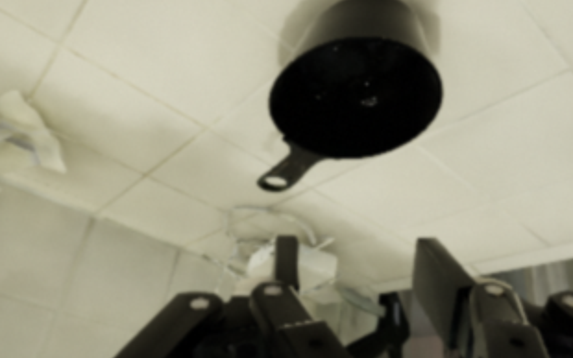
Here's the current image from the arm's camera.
Quick one: depth of the crumpled sheet located at x=15, y=130, in inches? Number only.
=> 15.5
Which is closer to the camera if you compare the white adapter box located at x=256, y=262 and the black container located at x=328, y=80?
=> black container
Say the depth of pixel x=326, y=189. Use inches. Number only.
=> 16.3
Not the pixel distance, the real one: how far is the black container located at x=328, y=80 from the white adapter box located at x=256, y=262, in inches? Number only.
=> 11.3
Estimate how far from the lens pixel x=568, y=218 is. Use inches. Number only.
=> 15.7
Of the two, pixel x=535, y=340 and pixel x=156, y=119, which one is farther back?
=> pixel x=156, y=119
Could you estimate how far pixel x=207, y=131 is from the camera, in inches? Number only.
=> 14.5
camera to pixel x=252, y=233 distance pls
Use inches. Number only.
=> 20.5
